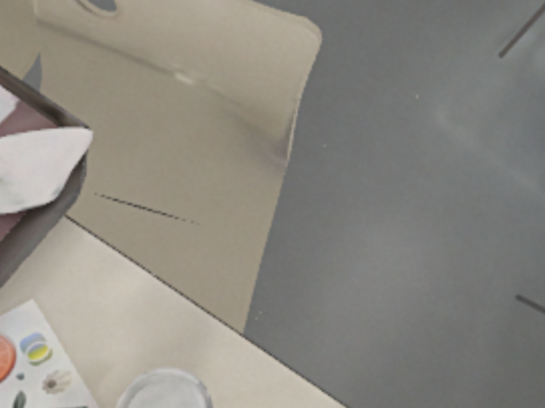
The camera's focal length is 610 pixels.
Between the surface at (27, 143) and the surface at (258, 119), the nearer to the camera turns out to be the surface at (27, 143).
Between the white crumpled napkin at pixel (9, 181) and the surface at (220, 292), the nearer to the camera turns out to be the white crumpled napkin at pixel (9, 181).
Between the surface at (33, 151) and the surface at (264, 185), the nearer to the camera turns out to be the surface at (33, 151).
Between the surface at (47, 55) and the surface at (151, 143), the nearer to the camera turns out to be the surface at (47, 55).
